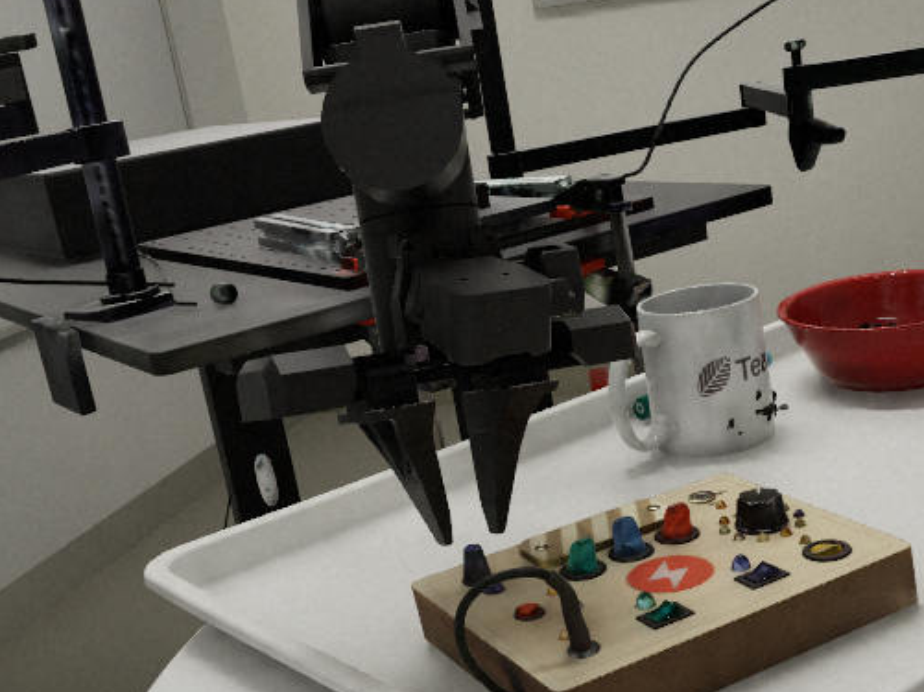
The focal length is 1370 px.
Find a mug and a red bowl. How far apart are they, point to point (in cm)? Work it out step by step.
Mug: pixel (687, 408), depth ~ 88.2 cm
Red bowl: pixel (825, 312), depth ~ 105.3 cm
Gap across the image ~ 14.3 cm
Depth gap = 105.3 - 88.2 = 17.1 cm
Distance = sqrt(gap across the image**2 + depth gap**2) = sqrt(14.3**2 + 17.1**2) = 22.3 cm
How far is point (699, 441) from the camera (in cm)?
88.7
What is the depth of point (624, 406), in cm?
86.8
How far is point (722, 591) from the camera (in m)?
0.618
